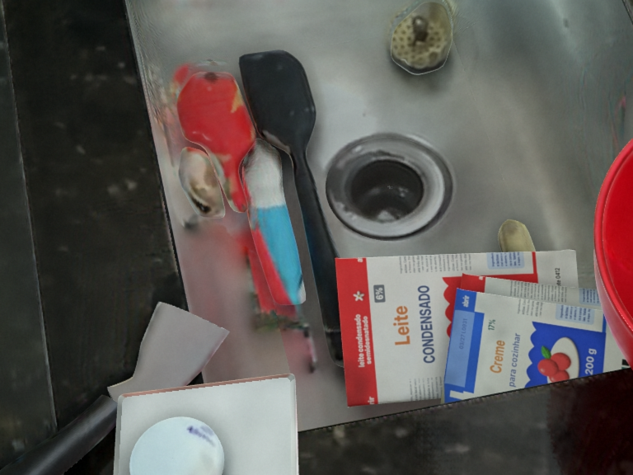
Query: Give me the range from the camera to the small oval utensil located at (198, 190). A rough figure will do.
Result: ~1.1 m.
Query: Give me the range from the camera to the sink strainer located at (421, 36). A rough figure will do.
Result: ~1.2 m.
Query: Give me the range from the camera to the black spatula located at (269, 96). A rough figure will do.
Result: ~1.2 m.
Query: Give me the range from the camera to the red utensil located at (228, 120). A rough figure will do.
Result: ~1.2 m.
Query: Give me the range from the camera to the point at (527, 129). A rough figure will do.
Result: ~1.2 m.
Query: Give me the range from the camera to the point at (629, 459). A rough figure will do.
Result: ~0.9 m.
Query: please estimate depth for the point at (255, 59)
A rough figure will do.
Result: ~1.2 m.
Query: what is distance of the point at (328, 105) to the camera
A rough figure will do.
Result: ~1.2 m.
